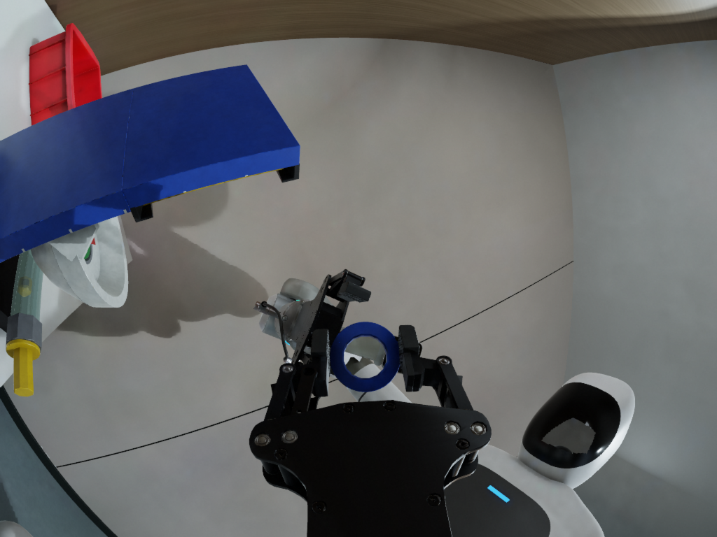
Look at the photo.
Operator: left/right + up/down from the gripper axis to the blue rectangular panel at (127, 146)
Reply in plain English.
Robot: Shift 14.1cm left and 10.7cm up.
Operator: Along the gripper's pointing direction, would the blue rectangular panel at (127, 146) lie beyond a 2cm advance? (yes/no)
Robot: Yes
